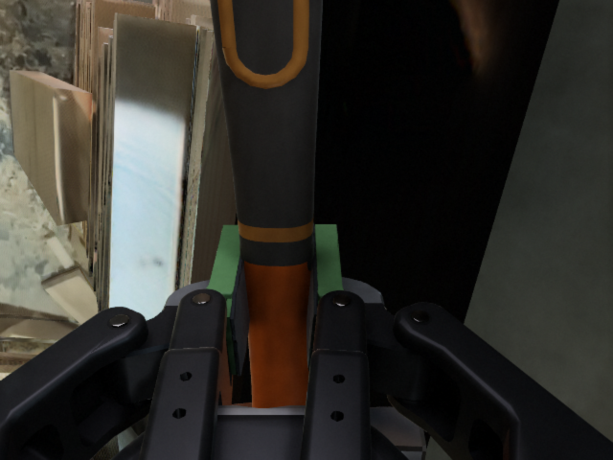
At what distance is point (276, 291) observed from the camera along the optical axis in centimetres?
14.9

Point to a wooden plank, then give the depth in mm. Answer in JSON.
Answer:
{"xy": [141, 214], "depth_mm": 658}

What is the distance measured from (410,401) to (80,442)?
0.077 meters

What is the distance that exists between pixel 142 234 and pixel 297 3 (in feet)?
1.970

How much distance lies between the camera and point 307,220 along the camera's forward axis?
14.0 cm

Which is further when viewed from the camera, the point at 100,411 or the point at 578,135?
the point at 578,135

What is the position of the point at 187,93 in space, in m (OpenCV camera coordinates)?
(-0.145, -0.165, 0.626)

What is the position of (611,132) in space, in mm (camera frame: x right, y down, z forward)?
(196, -63, 332)

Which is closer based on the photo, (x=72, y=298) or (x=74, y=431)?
(x=74, y=431)

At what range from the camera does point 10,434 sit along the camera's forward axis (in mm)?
96

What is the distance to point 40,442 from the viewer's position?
11.5 cm

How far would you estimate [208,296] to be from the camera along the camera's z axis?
128 millimetres

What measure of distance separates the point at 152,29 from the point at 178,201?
0.687 feet

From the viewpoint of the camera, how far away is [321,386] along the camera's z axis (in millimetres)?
98

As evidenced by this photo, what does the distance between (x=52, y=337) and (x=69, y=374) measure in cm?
158.5

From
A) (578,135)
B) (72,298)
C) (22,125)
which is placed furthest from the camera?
(72,298)

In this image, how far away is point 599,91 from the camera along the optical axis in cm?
34.0

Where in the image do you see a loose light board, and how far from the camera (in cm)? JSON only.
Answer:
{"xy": [58, 132], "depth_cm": 82.2}

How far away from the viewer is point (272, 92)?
118 millimetres
